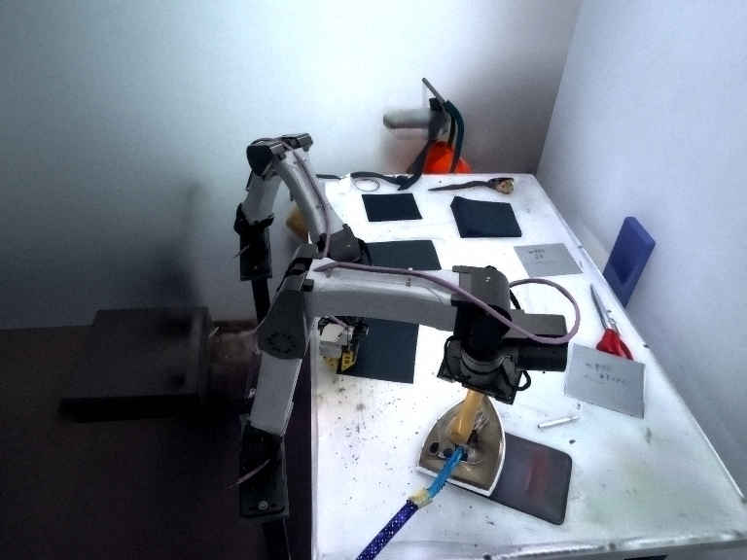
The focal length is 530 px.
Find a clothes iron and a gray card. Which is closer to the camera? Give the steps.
Clothes iron: pixel (471, 446), depth ≈ 92.8 cm
Gray card: pixel (556, 256), depth ≈ 143.1 cm
Compare the depths: 92.8 < 143.1
Closer to the camera: clothes iron
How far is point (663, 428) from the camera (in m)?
1.029
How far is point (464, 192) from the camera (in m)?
1.670
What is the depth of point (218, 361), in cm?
212.3
